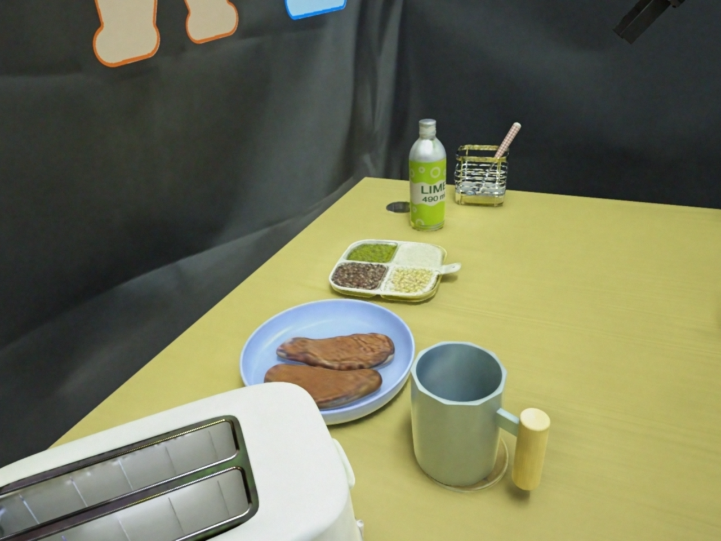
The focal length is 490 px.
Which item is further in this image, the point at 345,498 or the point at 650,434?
the point at 650,434

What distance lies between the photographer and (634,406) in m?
0.53

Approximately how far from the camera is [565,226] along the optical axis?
897 millimetres

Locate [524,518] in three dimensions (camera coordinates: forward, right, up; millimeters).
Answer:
(428, 142, -215)

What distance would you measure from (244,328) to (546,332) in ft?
1.34

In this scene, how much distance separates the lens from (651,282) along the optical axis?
2.381 feet

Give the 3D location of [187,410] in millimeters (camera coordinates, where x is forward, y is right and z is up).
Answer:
(338, -118, -96)

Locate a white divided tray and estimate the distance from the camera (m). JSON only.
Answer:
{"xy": [380, 273], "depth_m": 0.759}

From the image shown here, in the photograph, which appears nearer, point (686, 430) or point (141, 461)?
point (141, 461)

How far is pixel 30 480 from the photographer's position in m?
0.30

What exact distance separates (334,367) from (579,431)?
27.2 centimetres

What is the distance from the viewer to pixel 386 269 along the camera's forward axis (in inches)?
30.31

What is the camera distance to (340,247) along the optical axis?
34.96 inches

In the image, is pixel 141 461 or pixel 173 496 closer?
pixel 173 496

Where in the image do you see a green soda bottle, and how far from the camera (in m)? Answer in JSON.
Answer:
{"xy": [434, 154], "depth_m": 0.846}

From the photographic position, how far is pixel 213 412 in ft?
1.09

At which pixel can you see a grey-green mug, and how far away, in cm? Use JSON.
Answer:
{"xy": [447, 394], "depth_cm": 49.7}

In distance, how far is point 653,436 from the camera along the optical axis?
1.615 ft

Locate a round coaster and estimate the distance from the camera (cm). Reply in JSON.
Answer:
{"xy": [501, 451], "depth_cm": 48.4}

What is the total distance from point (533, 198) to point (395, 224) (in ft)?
0.98

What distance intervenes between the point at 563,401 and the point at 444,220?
0.46m

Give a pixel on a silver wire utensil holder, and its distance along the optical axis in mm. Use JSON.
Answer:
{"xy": [492, 189], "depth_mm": 1043}
